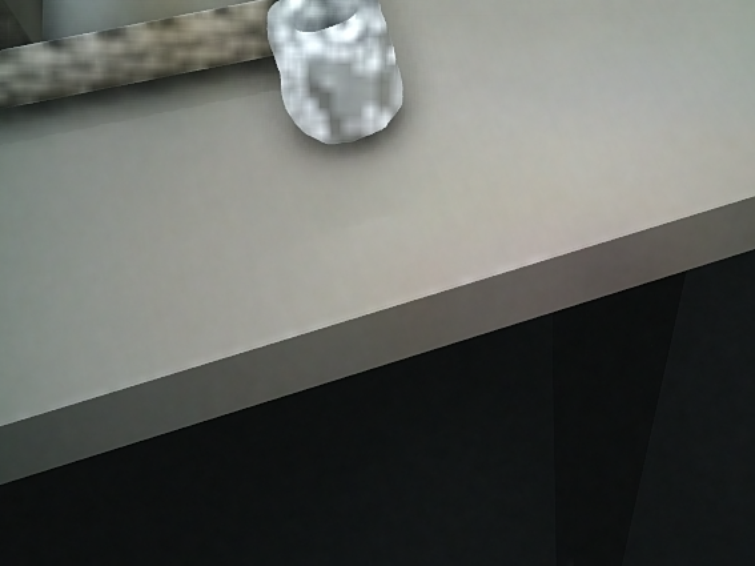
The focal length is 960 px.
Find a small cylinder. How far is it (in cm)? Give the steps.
Position in the image: (354, 100)
Endpoints: (280, 79), (393, 52)
Size in the image = √((393 − 280)² + (79 − 52)²) = 116 px
Actual size ≈ 1.8 cm
Depth = focal length × actual size ÷ size in the image = 960 × 1.8 ÷ 116 = 14.9 cm
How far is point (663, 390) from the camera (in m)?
0.947
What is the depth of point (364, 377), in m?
0.969
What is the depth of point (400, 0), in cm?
17.9
